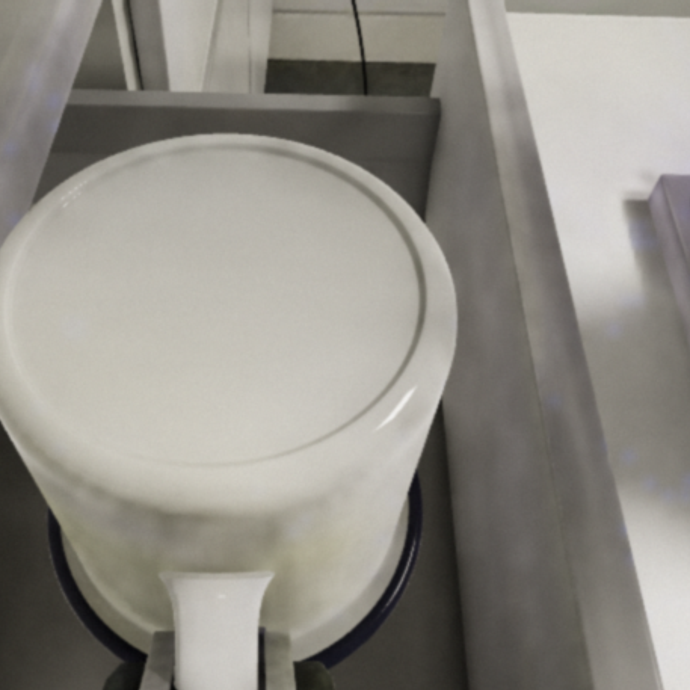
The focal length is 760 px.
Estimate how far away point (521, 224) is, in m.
0.280
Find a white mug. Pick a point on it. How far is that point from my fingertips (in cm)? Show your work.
Where the fingertips would meet: pixel (222, 682), depth ≈ 13.9 cm
White mug: pixel (249, 304), depth ≈ 12.2 cm
Ahead = object depth - fingertip depth = 12.2 - 13.9 = -1.7 cm
Right of the fingertips ≈ 0.5 cm
Down from the fingertips ≈ -6.8 cm
Distance = √(ahead² + right² + down²) = √((-1.7)² + 0.5² + (-6.8)²) = 7.0 cm
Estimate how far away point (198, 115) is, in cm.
43.8
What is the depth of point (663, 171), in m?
0.419
